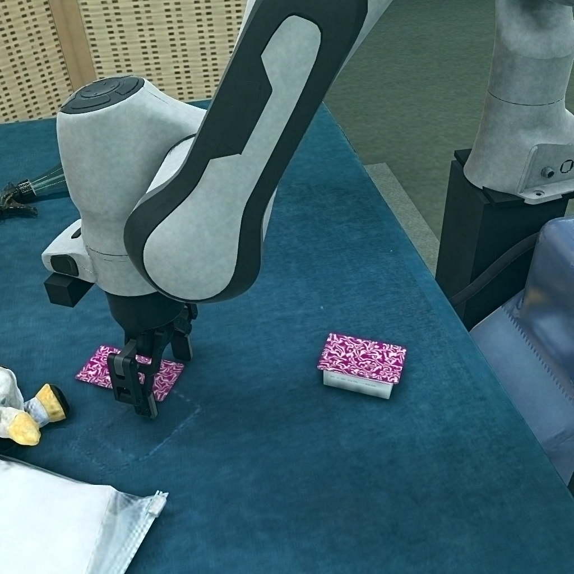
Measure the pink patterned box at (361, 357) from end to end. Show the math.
True span ≈ 8.7 cm
Edge pixels: (323, 350), (402, 366)
Span in the image = √((402 - 323)² + (366 - 350)²) = 81 px
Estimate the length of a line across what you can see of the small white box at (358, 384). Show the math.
True span ≈ 7.4 cm
Edge pixels: (323, 378), (391, 391)
Span in the image = √((391 - 323)² + (391 - 378)²) = 69 px
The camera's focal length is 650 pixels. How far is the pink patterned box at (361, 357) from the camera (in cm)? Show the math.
Depth = focal length × true span / span in the image = 650 × 8.7 / 81 = 69.8 cm
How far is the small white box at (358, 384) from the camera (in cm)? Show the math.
Depth = focal length × true span / span in the image = 650 × 7.4 / 69 = 69.7 cm
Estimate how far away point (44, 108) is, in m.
1.657
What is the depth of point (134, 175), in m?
0.512
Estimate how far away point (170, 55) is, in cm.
168.9
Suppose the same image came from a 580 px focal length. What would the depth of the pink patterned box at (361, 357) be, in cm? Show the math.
Depth = focal length × true span / span in the image = 580 × 8.7 / 81 = 62.3 cm
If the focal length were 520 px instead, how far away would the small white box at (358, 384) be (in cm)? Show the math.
Depth = focal length × true span / span in the image = 520 × 7.4 / 69 = 55.8 cm
